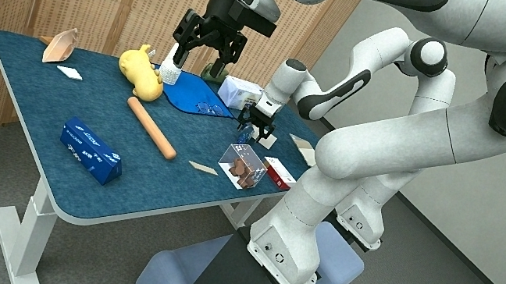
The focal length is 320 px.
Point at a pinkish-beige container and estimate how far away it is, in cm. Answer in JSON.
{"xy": [62, 43], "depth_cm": 91.2}
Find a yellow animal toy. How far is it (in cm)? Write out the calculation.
Pixel: (145, 87)
Endpoints: (127, 77), (158, 70)
Span in pixels = √((158 - 127)² + (77 - 70)²) = 32 px
True span ≈ 10.1 cm
Distance from the camera = focal length × true span / span in pixels = 320 × 10.1 / 32 = 101.0 cm
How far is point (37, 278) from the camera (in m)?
1.146
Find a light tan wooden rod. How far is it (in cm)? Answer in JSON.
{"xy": [165, 146], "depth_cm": 88.1}
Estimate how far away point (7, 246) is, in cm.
116.8
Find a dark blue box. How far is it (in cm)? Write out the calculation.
Pixel: (87, 152)
Endpoints: (65, 122), (116, 177)
Span in pixels = √((116 - 65)² + (177 - 122)²) = 75 px
True span ≈ 15.7 cm
Distance from the camera = focal length × true span / span in pixels = 320 × 15.7 / 75 = 67.0 cm
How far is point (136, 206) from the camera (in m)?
0.700
